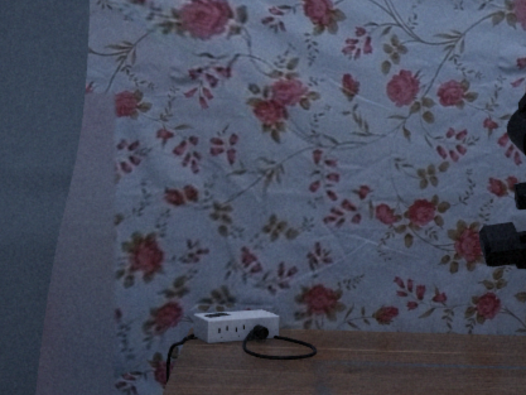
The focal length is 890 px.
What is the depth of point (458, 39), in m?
1.620
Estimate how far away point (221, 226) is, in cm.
166.5
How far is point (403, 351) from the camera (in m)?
1.502
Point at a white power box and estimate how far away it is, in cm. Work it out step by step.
Position in the image: (249, 319)
Edge pixels: (193, 329), (278, 323)
Size in pixels = √((278 − 193)² + (329 − 323)²) = 85 px
Physical size ≈ 15.1 cm
Distance = focal length × physical size ÷ size in pixels = 890 × 15.1 ÷ 85 = 158.1 cm
